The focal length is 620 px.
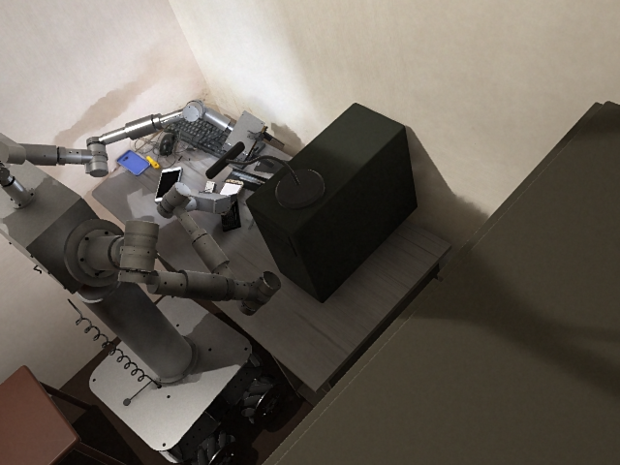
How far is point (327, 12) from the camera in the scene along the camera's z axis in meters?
1.52

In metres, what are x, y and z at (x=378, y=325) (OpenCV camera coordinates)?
(0.185, 0.253, 1.671)

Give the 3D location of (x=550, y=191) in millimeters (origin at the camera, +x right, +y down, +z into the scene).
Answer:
(372, -64, 951)

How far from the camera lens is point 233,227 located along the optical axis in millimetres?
1978

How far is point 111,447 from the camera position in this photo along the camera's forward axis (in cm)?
244.9

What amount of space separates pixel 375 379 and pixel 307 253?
74.0cm

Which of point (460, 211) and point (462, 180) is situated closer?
point (462, 180)

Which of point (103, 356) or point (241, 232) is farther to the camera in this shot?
point (103, 356)

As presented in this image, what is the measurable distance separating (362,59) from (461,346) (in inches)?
36.63

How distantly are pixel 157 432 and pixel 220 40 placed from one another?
135.8 cm

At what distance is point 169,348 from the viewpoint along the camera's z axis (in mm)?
2115

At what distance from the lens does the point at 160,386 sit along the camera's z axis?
7.327ft

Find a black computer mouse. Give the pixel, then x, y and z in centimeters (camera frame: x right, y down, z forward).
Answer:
[168,137], at (-52.6, -35.4, 228.5)

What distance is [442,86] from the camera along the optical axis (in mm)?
1398

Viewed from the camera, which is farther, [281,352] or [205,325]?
[205,325]

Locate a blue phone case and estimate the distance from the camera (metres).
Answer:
(131, 163), 2.302 metres

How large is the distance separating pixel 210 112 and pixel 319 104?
36.6cm

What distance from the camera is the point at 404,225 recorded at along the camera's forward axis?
6.033 feet

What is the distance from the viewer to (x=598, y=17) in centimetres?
99.0
